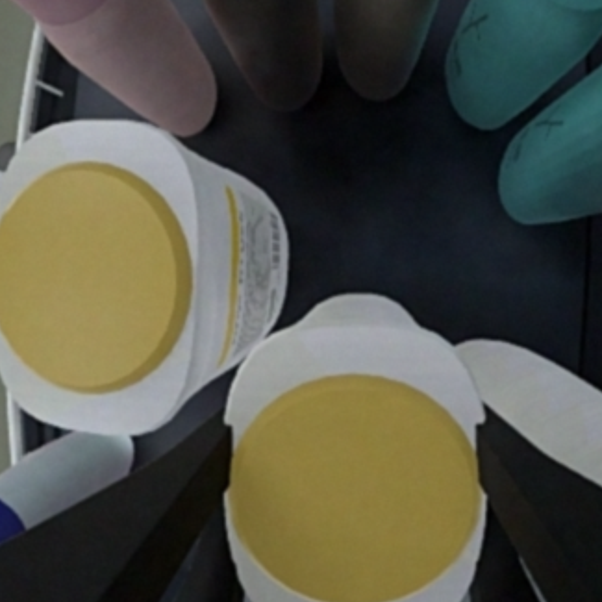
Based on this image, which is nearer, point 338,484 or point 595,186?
point 338,484

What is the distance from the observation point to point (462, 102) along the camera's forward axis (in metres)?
0.273

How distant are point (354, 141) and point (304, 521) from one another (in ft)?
0.821

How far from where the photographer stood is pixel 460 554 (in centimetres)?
9.0

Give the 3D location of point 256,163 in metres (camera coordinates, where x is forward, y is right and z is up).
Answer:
(0.312, -0.025, 0.074)

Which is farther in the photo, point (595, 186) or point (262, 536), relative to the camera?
point (595, 186)

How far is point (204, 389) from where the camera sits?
0.324m

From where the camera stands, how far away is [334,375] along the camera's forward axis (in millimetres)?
94

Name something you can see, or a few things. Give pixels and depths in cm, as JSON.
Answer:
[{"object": "pink bottle", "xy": [156, 43], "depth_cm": 19.4}, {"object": "brown bottle", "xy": [258, 45], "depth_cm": 19.6}, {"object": "white bottle", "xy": [239, 306], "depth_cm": 15.3}, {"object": "teal bottle", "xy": [552, 186], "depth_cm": 21.0}]

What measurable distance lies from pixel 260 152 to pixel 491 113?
12.6 centimetres

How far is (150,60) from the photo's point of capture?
7.75 inches

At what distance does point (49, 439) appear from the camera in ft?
1.097

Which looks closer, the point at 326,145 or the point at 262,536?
the point at 262,536

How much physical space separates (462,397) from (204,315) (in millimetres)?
48

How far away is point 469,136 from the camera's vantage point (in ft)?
0.991

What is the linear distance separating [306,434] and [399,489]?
0.017 m

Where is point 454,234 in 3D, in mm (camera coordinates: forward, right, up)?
(307, 83, 36)

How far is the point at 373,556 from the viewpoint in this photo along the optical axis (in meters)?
0.090
